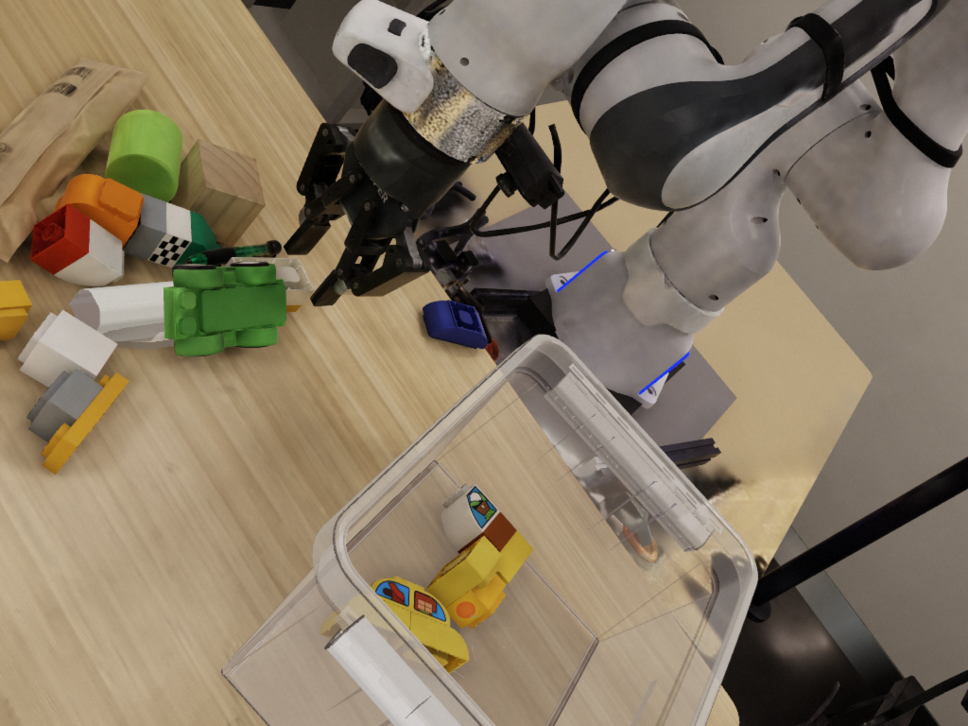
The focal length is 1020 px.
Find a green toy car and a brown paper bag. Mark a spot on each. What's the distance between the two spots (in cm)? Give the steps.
Green toy car: at (253, 287), depth ~ 72.3 cm
Brown paper bag: at (83, 112), depth ~ 75.3 cm
Difference in the image plane ~ 18.7 cm
Depth difference = 75.3 - 72.3 = 3.0 cm
Distance = sqrt(difference in the image plane**2 + depth difference**2) = sqrt(18.7**2 + 3.0**2) = 18.9 cm
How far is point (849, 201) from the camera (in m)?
0.923
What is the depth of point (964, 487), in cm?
101.9
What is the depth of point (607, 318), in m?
1.089
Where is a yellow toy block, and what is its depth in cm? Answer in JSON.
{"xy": [478, 594], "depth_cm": 71.3}
